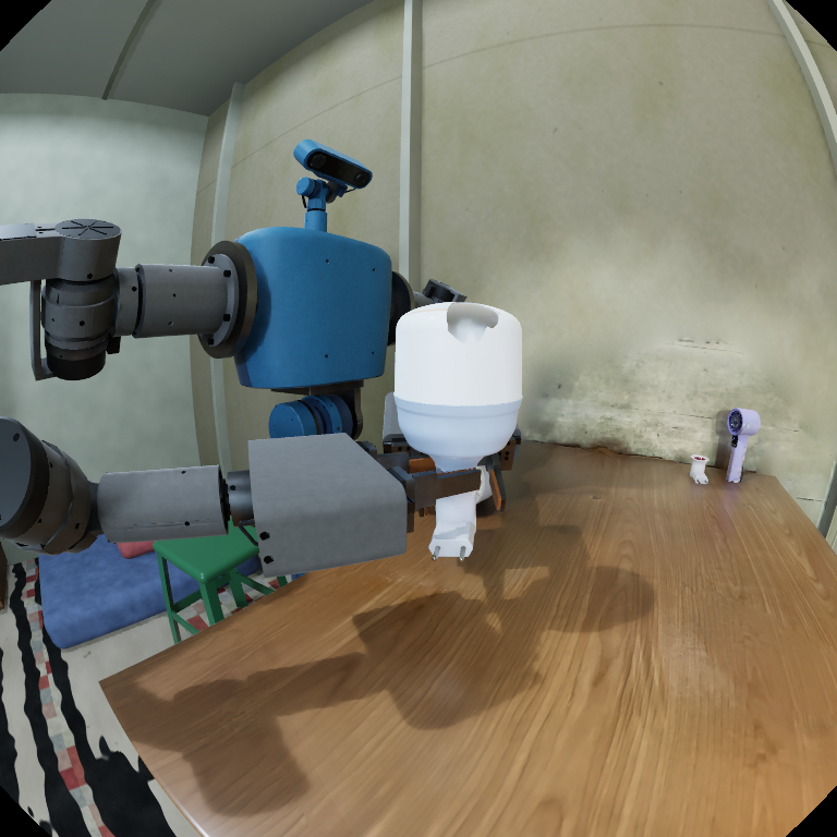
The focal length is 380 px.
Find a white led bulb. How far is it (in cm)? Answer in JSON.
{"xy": [471, 355], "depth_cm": 23.4}
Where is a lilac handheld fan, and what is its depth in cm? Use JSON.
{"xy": [739, 424], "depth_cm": 59.6}
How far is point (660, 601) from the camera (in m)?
0.326
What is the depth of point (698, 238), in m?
0.660
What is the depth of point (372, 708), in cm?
22.9
